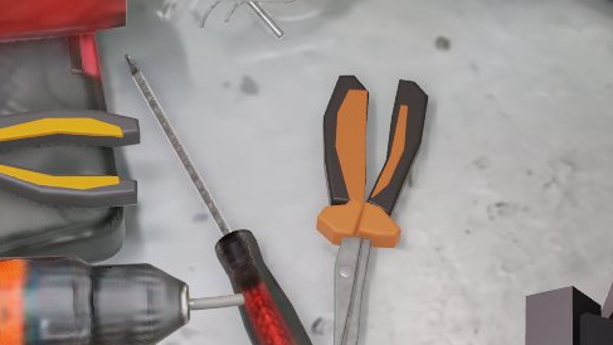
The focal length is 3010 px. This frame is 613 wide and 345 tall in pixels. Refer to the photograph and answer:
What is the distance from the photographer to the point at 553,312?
1225 millimetres

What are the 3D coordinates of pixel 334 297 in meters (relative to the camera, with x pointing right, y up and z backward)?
(0.015, -0.067, -1.614)

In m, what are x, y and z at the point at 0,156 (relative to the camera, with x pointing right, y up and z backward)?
(-0.163, 0.008, -1.601)

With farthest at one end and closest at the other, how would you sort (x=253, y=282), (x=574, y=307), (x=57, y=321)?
1. (x=253, y=282)
2. (x=57, y=321)
3. (x=574, y=307)

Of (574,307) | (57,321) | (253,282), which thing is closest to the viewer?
(574,307)

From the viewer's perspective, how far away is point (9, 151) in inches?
63.08

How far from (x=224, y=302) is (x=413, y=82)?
307 mm

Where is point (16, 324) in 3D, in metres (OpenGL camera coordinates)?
(-0.131, -0.069, -1.368)

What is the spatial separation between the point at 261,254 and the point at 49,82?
0.147 meters

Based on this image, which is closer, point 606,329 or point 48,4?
point 606,329

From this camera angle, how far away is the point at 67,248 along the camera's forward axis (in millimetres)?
1591

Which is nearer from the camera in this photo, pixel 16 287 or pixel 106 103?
pixel 16 287

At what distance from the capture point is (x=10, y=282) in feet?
4.500

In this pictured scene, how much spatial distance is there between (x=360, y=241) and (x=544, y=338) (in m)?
0.407

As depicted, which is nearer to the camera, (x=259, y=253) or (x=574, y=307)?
(x=574, y=307)

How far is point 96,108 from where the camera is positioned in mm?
1616

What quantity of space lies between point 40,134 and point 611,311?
39.5cm

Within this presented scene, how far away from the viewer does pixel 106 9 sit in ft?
5.300

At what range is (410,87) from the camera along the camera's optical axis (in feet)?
5.453

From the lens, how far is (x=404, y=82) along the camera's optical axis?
1.663 m

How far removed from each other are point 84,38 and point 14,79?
0.046m

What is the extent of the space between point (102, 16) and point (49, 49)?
3.5 cm

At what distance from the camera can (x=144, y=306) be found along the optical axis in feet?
4.513
